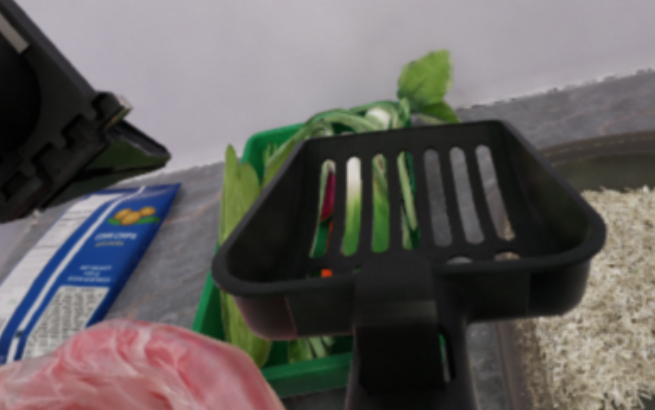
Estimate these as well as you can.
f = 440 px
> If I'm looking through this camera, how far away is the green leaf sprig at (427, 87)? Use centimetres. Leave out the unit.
56
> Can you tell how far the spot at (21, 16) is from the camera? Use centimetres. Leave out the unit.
22
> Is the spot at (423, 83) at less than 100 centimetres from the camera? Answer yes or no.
yes
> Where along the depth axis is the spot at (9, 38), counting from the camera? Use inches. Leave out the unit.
8
